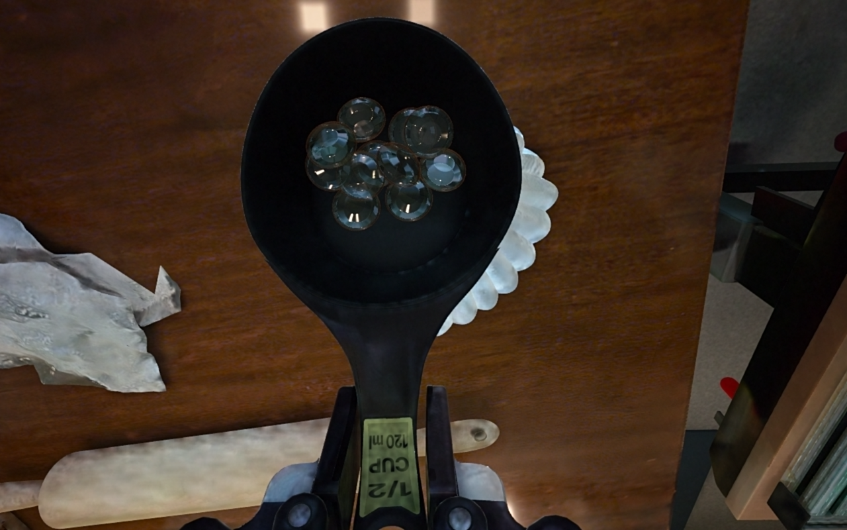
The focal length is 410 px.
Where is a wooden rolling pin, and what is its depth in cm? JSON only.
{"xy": [234, 464], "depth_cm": 30.7}
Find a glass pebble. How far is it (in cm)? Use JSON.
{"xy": [330, 139], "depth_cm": 13.6}
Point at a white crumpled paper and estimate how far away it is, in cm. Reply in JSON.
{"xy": [94, 307], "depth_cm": 26.5}
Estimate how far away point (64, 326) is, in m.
0.27
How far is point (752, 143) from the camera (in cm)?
99.5
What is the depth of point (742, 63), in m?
0.92
